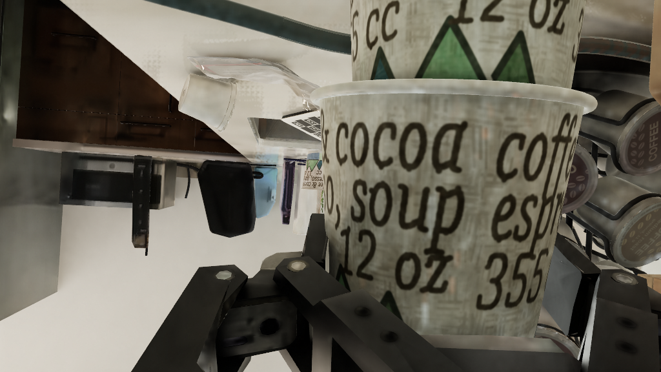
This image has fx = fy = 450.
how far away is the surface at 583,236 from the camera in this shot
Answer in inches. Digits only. 27.4
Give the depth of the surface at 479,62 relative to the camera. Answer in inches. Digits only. 4.6
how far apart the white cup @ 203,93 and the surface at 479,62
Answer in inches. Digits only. 13.5
